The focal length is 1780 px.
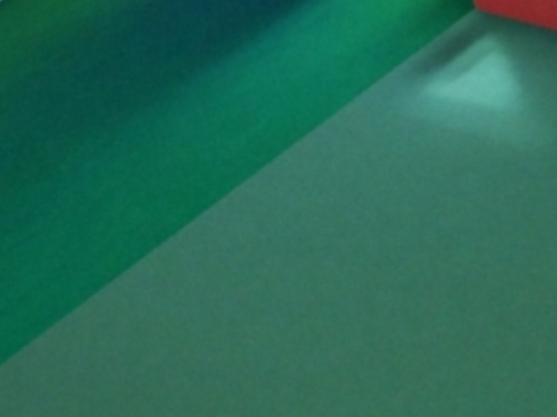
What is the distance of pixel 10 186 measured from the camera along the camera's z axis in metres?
0.95

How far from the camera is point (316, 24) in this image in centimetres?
103.8

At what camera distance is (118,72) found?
103.2cm

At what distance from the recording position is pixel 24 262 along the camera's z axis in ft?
2.90

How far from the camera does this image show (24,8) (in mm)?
1128

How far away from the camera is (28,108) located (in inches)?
39.98

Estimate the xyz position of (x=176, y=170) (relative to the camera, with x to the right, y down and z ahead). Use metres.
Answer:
(-0.052, -0.020, 0.929)

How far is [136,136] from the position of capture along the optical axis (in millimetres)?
966

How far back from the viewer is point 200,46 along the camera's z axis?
3.416 ft

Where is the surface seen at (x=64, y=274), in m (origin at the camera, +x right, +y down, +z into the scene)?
(-0.102, 0.031, 0.867)

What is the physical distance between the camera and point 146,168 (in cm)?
93.6
